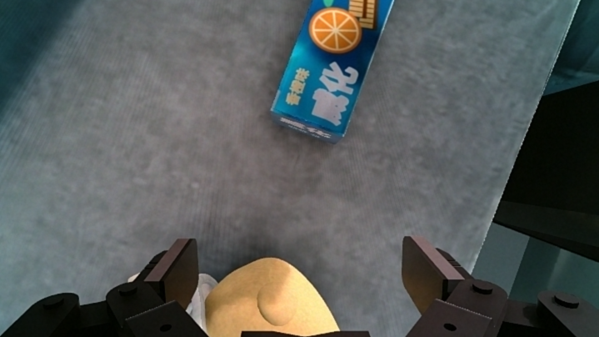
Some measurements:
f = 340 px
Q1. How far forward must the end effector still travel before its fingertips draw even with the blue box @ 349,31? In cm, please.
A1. Roughly 11.2 cm

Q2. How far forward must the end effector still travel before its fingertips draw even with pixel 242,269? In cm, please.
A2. Roughly 8.3 cm

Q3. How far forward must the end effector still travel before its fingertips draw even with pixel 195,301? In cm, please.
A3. Roughly 4.7 cm

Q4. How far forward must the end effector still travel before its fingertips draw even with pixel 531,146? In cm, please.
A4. Roughly 26.6 cm

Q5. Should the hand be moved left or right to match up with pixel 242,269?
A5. Left

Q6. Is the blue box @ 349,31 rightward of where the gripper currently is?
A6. Yep

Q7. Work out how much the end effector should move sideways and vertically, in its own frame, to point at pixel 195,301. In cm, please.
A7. Left: 6.0 cm / down: 5.4 cm

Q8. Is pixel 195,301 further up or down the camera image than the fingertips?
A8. Down

